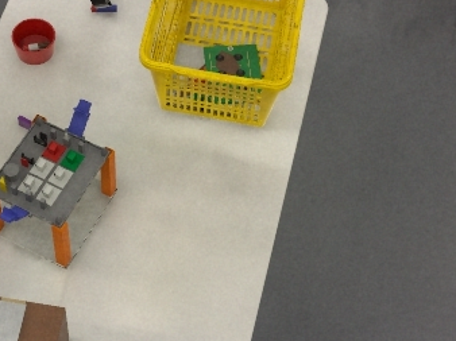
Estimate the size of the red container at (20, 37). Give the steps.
Real span ~ 8.7 cm
Edge pixels: (33, 18), (33, 64)
Apparent span = 64 - 18 = 46 px
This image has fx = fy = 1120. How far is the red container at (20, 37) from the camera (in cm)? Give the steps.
Distance from the camera = focal length * real span / apparent span = 1120 * 8.7 / 46 = 211.8 cm
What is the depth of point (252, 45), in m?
2.091
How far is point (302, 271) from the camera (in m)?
2.595
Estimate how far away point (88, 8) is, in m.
2.137
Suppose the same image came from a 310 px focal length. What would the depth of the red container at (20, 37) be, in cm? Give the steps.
Distance from the camera = focal length * real span / apparent span = 310 * 8.7 / 46 = 58.6 cm
